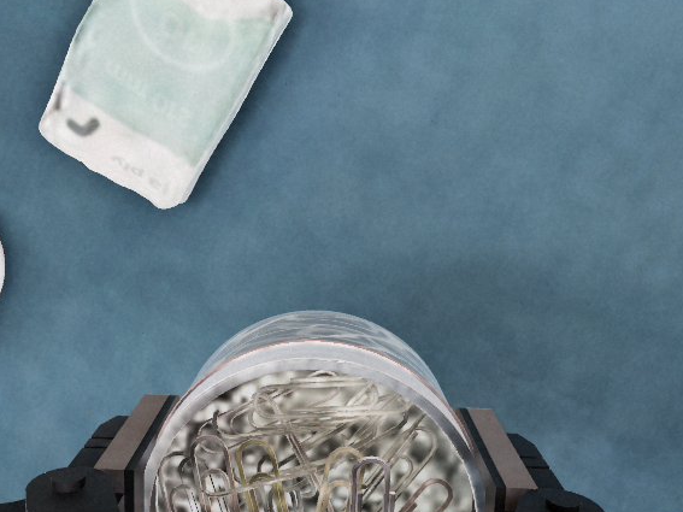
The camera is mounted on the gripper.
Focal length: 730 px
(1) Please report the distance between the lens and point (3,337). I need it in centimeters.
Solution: About 25.2 cm from the camera.
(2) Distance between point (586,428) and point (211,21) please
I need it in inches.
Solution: Best guess: 7.4 in.
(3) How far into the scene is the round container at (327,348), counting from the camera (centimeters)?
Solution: 12.4 cm from the camera.
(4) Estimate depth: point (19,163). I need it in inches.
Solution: Depth: 9.4 in.
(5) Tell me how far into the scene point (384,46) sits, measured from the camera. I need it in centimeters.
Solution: Depth: 23.4 cm.
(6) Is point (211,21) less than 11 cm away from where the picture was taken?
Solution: No.
